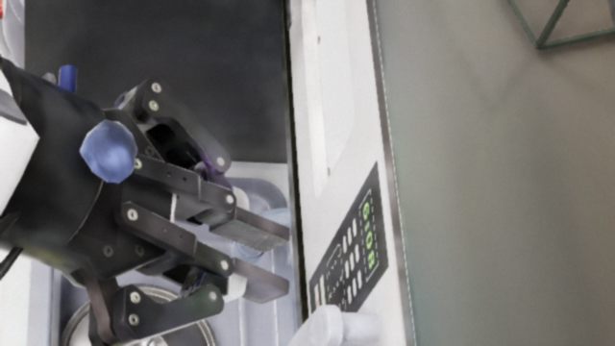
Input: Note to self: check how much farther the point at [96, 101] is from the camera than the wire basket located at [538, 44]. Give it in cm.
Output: 29.0 cm
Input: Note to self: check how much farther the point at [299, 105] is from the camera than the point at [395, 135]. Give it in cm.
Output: 17.4 cm
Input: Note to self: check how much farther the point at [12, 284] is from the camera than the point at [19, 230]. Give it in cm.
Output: 32.2 cm
